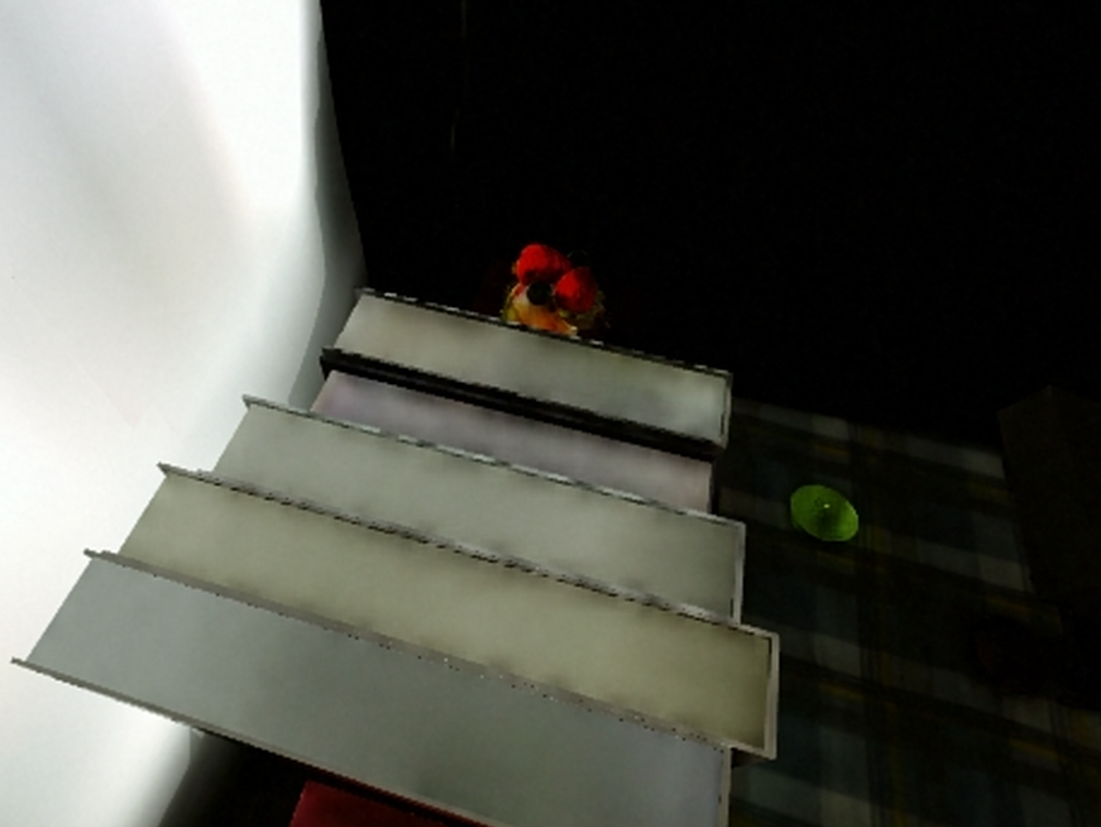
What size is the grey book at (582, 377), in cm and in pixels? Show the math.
Physical size ≈ 15.3 cm
Edges: (348, 321), (730, 413)
Size in the image = √((730 - 348)² + (413 - 321)²) = 393 px
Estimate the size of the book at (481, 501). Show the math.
Physical size ≈ 15.9 cm
Edges: (233, 433), (742, 574)
Size in the image = √((742 - 233)² + (574 - 433)²) = 528 px
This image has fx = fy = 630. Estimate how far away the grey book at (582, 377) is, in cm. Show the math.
Depth = focal length × physical size / size in the image = 630 × 15.3 / 393 = 24.5 cm
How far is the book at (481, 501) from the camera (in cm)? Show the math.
Depth = focal length × physical size / size in the image = 630 × 15.9 / 528 = 19.0 cm
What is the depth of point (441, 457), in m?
0.196
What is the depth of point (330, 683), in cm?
15.9
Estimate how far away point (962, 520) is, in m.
0.450
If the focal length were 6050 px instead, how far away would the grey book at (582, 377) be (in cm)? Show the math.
Depth = focal length × physical size / size in the image = 6050 × 15.3 / 393 = 235.5 cm
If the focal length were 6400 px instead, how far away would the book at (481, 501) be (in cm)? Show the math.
Depth = focal length × physical size / size in the image = 6400 × 15.9 / 528 = 192.7 cm
